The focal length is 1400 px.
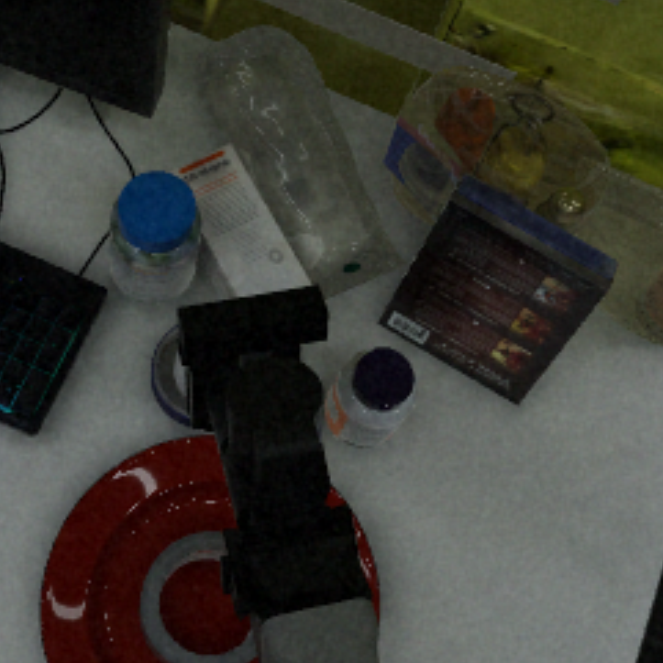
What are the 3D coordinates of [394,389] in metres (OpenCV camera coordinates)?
(0.048, 0.043, 1.066)

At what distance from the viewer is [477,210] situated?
1058 mm

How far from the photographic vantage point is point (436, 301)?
114.3 cm

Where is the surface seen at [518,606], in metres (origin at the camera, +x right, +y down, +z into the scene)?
(0.150, 0.220, 1.143)

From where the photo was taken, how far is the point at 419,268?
44.23 inches

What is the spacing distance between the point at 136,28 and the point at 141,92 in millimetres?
90

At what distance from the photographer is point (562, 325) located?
1.101 metres

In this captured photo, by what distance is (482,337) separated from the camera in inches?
45.24

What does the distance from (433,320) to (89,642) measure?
371 millimetres

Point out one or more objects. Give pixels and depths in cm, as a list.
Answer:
- clear container (658, 292): 115.0 cm
- dark case (526, 306): 110.2 cm

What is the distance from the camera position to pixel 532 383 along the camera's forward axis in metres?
1.164

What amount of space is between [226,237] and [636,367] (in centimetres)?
37.6

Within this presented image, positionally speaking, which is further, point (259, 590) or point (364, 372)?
point (364, 372)

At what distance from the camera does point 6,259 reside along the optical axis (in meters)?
1.142

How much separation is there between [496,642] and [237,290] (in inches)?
13.66

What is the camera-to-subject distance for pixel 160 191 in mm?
1060
